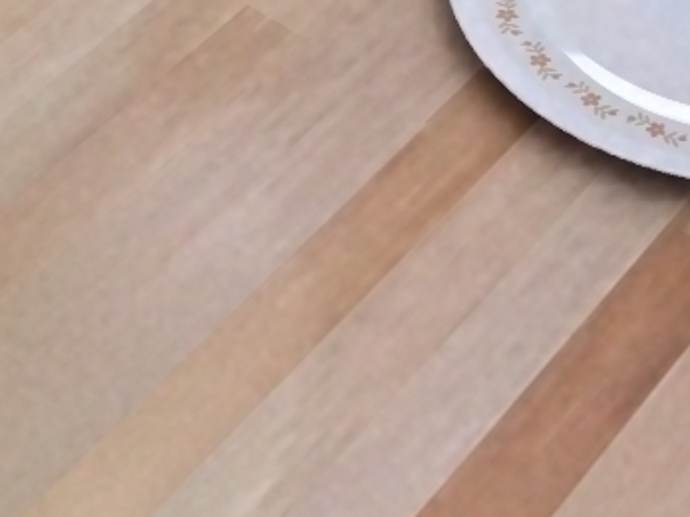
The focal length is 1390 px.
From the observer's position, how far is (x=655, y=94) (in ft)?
1.741

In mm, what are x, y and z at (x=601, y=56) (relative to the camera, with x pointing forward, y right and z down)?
(546, 102, -80)

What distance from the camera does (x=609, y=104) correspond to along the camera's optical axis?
52.1cm

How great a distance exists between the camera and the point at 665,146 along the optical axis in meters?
0.503

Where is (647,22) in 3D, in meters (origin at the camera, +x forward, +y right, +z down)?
(0.558, 0.123, -0.096)

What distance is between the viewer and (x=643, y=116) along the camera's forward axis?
0.516 metres

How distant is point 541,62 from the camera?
0.535 meters

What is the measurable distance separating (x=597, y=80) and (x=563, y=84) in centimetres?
1.5

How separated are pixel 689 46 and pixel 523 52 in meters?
0.069

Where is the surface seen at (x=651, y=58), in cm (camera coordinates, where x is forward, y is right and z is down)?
(54.6, 12.2, -7.9)

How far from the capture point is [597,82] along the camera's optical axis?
1.741 feet

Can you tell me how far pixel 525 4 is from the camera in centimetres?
55.8

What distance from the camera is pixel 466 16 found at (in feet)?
1.797

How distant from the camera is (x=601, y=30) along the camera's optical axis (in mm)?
557
